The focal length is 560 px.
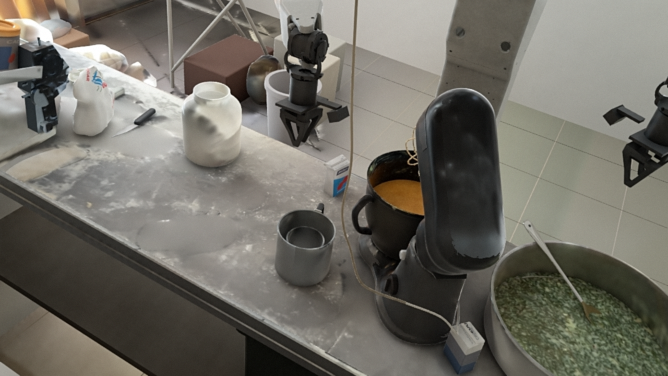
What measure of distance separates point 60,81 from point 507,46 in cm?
115.6

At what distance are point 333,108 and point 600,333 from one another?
0.737m

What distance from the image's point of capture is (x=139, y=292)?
1.680m

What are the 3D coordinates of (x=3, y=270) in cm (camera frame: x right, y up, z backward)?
(-98.5, -24.6, -167.9)

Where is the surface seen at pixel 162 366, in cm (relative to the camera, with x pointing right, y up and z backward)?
(-45.6, -47.4, -150.1)

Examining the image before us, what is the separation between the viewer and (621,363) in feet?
3.733

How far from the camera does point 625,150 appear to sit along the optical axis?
1.035m

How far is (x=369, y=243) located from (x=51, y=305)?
966 mm

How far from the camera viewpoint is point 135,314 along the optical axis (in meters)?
1.618

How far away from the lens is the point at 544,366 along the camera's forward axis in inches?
43.63

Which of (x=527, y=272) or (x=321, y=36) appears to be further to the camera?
(x=527, y=272)

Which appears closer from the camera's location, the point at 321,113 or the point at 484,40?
the point at 321,113

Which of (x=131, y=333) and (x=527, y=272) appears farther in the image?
(x=131, y=333)

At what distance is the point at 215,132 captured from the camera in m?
1.418

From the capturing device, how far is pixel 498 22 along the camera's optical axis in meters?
1.381

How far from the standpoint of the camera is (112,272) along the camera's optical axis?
1726 millimetres

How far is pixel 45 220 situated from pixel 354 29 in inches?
61.08
